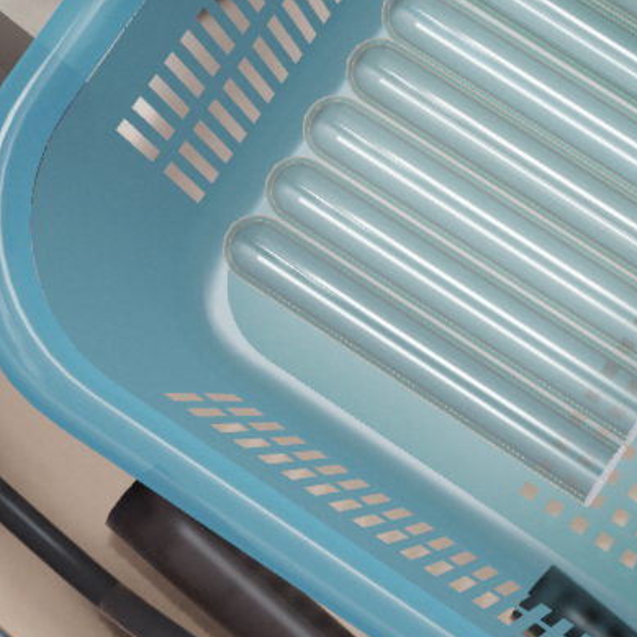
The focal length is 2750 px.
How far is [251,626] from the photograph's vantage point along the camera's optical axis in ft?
1.47

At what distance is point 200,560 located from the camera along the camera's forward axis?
44.9 cm

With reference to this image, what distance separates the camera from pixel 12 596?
46.3cm

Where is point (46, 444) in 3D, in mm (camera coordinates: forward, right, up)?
(468, -46, -21)

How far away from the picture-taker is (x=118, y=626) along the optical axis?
46.1cm

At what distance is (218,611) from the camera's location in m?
0.45

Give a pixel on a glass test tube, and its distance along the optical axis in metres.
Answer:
[601, 400], 0.450 metres

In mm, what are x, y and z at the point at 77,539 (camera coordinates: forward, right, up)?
(464, -41, -37)

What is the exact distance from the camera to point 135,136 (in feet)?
1.57

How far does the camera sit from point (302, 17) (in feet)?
1.58

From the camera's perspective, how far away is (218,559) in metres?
0.45
